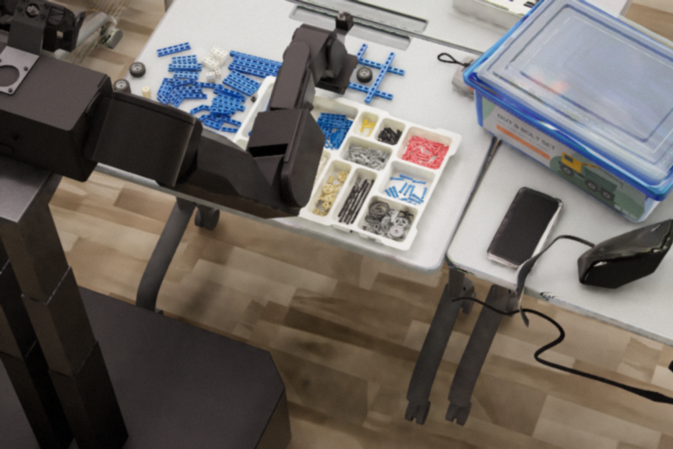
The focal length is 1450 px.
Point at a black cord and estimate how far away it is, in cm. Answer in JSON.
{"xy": [647, 394], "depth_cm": 251.9}
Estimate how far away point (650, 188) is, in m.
2.403
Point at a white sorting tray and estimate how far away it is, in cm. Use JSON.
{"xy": [354, 107], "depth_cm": 264.6}
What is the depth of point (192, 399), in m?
2.752
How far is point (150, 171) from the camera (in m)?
1.970
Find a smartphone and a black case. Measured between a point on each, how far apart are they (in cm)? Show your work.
Smartphone: pixel (509, 251), depth: about 248.3 cm
Black case: pixel (648, 250), depth: about 238.5 cm
Gap in the image plane: about 22.1 cm
Depth gap = 248.3 - 238.5 = 9.8 cm
Total distance = sqrt(gap in the image plane^2 + depth gap^2) = sqrt(22.1^2 + 9.8^2) = 24.2 cm
